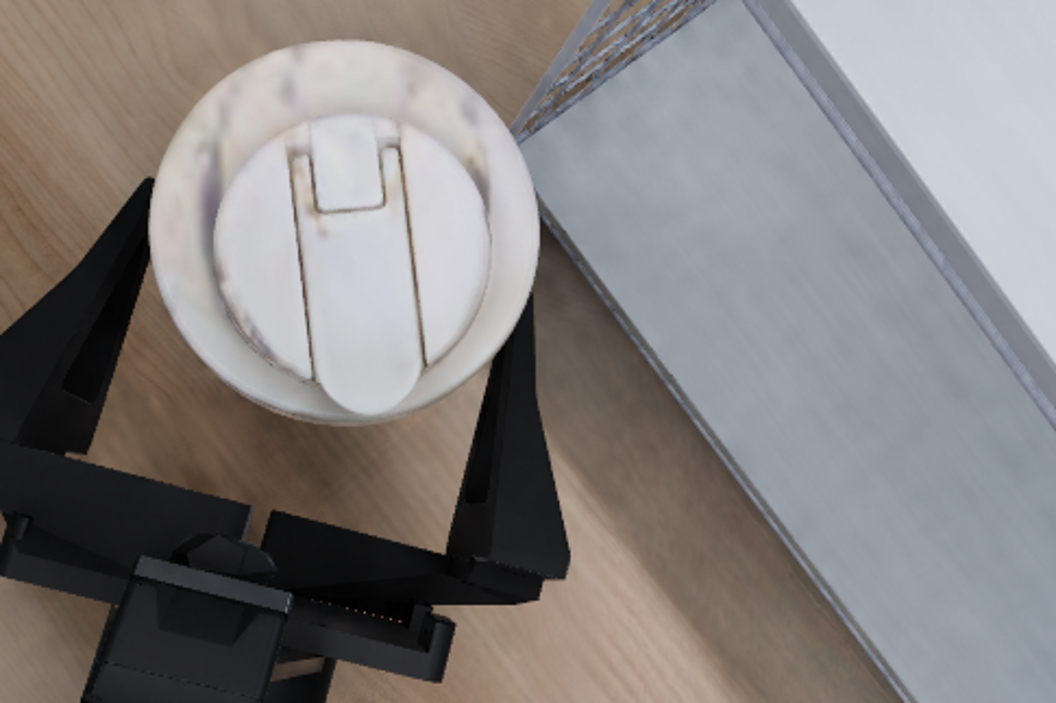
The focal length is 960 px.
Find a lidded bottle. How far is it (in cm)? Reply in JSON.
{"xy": [382, 231], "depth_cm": 19.1}
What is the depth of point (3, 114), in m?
0.358
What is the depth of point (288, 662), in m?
0.189
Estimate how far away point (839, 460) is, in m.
0.377
